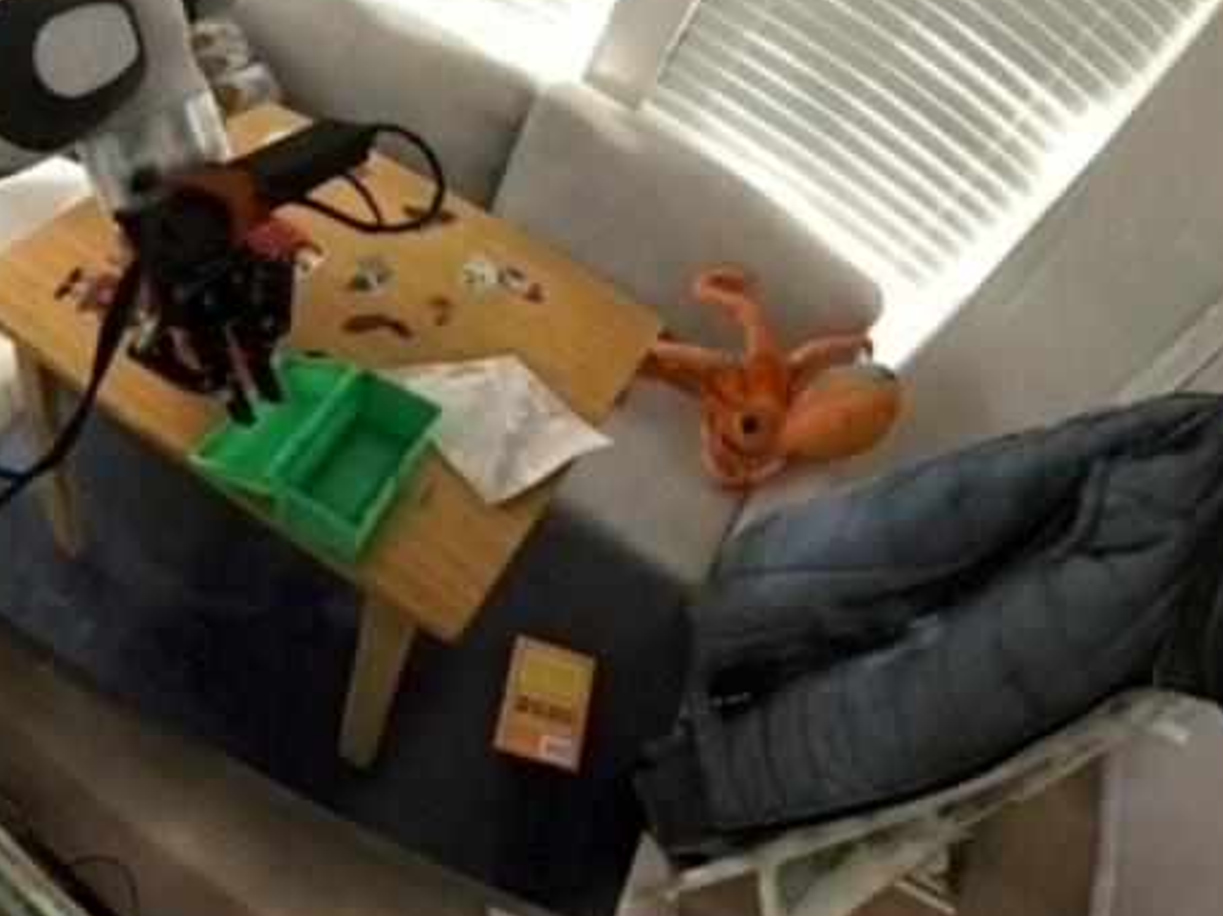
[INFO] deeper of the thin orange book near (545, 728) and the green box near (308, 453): the thin orange book
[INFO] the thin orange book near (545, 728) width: 0.13m
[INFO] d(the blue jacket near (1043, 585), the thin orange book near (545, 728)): 0.77m
